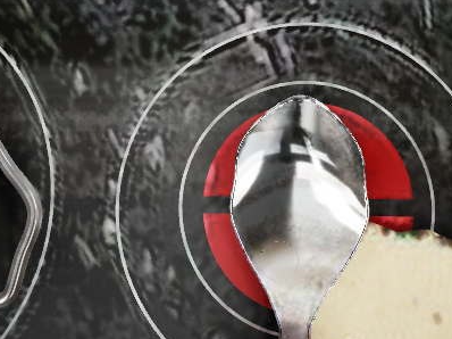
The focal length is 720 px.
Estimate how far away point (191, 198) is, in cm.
17.2
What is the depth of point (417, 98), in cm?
17.7
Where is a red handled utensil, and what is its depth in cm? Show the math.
Position in the image: (321, 193)
Endpoints: (236, 237), (363, 237)
Size in the image = 363 - 236 = 127 px
True size ≈ 2.9 cm
Distance = focal length × true size / size in the image = 720 × 2.9 / 127 = 16.4 cm
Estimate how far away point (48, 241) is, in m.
0.170
